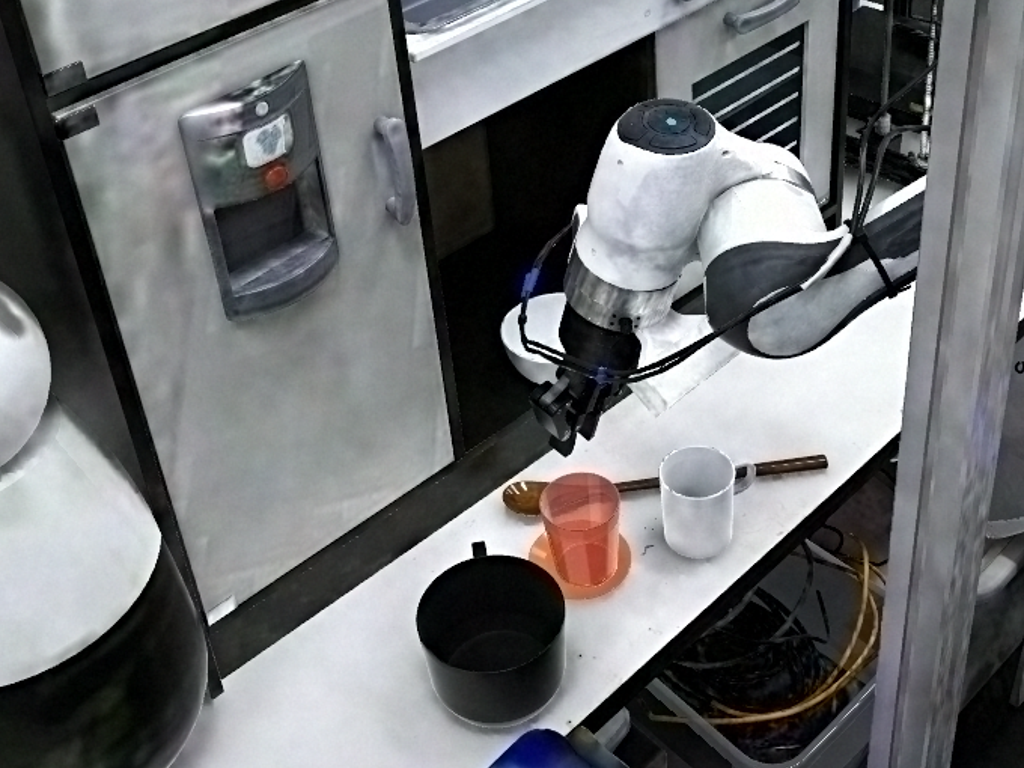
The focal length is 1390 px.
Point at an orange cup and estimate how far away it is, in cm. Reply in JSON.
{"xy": [579, 515], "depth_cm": 133.1}
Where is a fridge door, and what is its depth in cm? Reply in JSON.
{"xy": [250, 142], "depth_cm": 101.1}
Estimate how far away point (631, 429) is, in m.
1.481
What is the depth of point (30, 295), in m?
1.120
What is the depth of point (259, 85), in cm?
101.7
